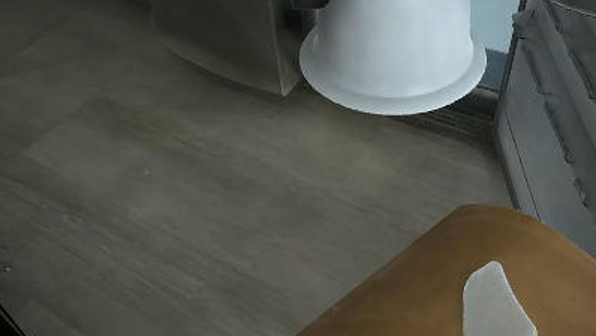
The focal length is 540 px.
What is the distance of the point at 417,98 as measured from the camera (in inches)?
3.95

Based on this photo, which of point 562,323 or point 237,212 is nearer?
point 562,323

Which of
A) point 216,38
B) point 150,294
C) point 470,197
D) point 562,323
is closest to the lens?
point 562,323

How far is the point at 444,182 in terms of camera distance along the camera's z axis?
1.083 m

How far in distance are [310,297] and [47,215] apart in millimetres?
567

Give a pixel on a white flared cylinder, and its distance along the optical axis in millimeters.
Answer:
(385,24), 92 millimeters

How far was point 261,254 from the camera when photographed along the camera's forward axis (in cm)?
100.9

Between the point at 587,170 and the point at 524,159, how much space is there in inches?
10.24

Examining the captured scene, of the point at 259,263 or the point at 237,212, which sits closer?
the point at 259,263

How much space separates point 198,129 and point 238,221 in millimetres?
287

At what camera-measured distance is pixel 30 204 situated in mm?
1137

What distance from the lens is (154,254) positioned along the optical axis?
1.029 m

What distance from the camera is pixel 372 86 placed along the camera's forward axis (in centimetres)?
10.1

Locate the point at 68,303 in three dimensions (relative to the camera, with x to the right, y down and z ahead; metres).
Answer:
(-0.400, 0.235, 0.977)

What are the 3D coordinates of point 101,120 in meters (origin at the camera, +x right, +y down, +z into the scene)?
(-0.465, -0.113, 1.295)

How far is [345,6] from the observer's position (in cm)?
9.4

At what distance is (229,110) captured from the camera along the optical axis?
4.204 feet

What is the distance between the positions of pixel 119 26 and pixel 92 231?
2.408 ft
